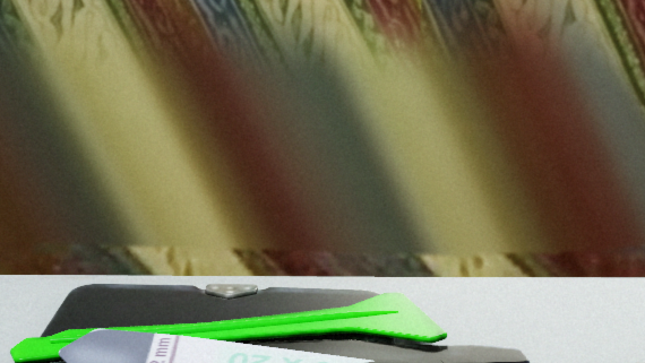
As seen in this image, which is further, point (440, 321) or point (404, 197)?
point (404, 197)

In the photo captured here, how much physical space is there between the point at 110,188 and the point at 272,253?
3.60 inches

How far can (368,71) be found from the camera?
522 mm

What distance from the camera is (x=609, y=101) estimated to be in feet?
1.67

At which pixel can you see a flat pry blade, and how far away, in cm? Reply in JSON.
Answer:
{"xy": [99, 348], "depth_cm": 27.5}

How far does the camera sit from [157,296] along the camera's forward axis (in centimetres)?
33.3

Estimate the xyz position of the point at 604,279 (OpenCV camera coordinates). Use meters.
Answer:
(0.100, 0.035, 0.372)

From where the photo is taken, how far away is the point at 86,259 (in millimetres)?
552

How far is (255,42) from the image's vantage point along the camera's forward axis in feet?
1.70

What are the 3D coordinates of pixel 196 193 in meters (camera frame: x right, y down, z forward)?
(-0.066, 0.006, 0.541)

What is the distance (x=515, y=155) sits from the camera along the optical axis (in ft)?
1.73

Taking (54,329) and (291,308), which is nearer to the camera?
(54,329)

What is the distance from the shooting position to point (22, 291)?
1.135 feet

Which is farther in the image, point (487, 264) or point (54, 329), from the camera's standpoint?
point (487, 264)

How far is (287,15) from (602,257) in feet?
0.66

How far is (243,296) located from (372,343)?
0.05 meters

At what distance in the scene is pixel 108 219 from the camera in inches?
21.48

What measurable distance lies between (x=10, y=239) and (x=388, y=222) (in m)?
0.20
